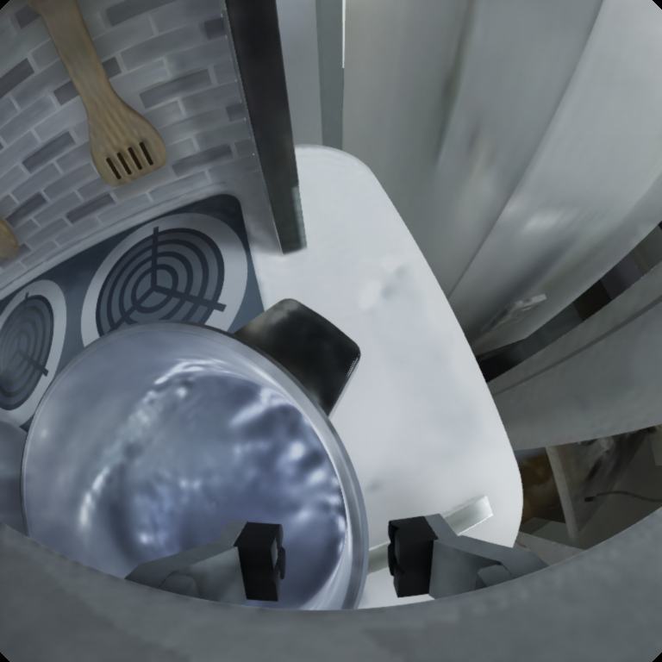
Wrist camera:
[request] Tell me: pixel [638, 332] or the small flat bar at [477, 515], which is nearer the camera?
[reply] the small flat bar at [477, 515]
[request] How far is pixel [96, 371] from the small flat bar at [477, 515]?
[reply] 163mm
[request] Tell me the distance from the viewpoint to pixel [515, 438].
[reply] 486mm
